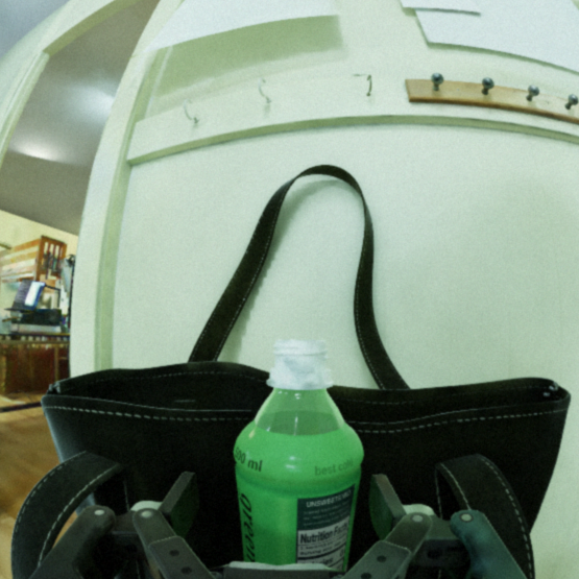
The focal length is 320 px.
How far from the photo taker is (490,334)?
334 millimetres

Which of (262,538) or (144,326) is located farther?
(144,326)

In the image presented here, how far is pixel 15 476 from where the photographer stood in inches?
37.55

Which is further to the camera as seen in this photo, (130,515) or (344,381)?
(344,381)

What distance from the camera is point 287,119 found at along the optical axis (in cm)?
42.3

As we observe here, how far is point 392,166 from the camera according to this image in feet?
1.293

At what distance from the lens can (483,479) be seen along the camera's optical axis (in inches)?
5.07

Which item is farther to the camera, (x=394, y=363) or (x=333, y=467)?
(x=394, y=363)

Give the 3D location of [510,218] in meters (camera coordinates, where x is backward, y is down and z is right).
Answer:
(-0.344, -0.100, 0.295)

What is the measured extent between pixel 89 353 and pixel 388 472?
18.94 inches

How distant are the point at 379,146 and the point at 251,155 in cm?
18.8

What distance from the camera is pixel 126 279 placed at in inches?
18.81

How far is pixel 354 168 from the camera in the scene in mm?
407

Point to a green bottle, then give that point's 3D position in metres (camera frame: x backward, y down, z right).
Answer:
(304, 520), at (-0.110, 0.098, 0.006)

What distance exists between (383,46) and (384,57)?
35mm

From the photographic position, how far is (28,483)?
0.942 metres

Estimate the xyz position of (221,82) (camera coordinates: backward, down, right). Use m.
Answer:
(-0.493, -0.386, -0.126)

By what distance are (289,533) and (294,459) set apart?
3.8 centimetres
